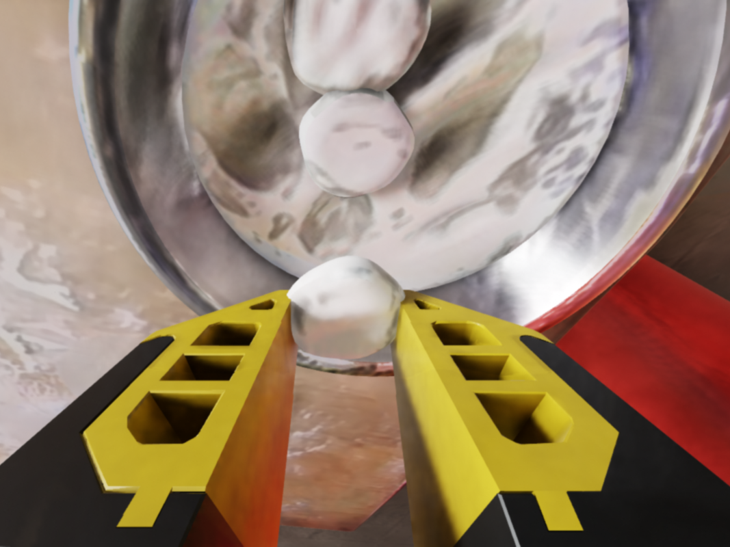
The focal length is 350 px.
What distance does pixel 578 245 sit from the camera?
0.116m

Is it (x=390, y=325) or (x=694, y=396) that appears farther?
(x=694, y=396)

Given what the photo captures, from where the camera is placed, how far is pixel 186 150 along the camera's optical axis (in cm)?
9.3

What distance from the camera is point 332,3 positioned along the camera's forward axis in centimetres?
7.2

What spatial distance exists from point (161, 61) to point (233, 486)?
0.088m

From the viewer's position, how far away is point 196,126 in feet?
0.292

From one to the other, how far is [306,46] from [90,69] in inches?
1.75

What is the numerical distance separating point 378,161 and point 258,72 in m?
0.038

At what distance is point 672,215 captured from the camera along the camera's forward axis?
101mm

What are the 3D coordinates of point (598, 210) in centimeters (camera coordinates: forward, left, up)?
(11.1, -7.1, 1.9)

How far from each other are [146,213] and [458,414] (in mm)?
84

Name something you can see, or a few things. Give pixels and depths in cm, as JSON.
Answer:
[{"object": "white dough ball", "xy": [366, 128], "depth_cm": 8.8}]

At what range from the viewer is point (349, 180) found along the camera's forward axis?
0.097 m

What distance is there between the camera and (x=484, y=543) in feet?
0.136

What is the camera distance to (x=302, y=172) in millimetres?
101

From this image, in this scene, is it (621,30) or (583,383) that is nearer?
(583,383)

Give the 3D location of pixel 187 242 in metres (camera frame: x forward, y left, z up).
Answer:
(0.096, 0.052, 0.009)

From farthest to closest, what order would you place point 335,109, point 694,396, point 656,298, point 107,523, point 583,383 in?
point 656,298
point 694,396
point 335,109
point 583,383
point 107,523
